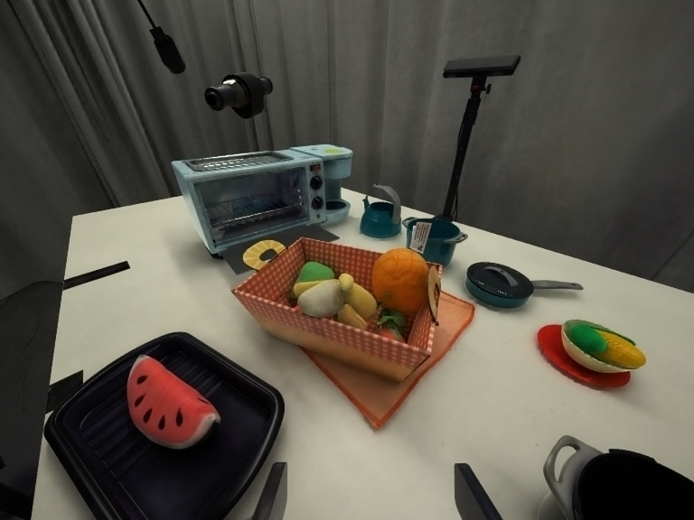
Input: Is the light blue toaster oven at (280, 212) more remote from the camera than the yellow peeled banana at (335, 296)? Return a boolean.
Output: True
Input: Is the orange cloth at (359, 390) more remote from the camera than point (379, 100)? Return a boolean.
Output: False
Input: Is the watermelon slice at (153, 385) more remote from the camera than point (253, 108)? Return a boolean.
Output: True
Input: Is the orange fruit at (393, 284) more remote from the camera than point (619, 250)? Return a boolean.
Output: False
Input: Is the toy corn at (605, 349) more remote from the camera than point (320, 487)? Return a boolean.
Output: True
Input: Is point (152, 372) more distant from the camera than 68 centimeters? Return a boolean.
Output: False
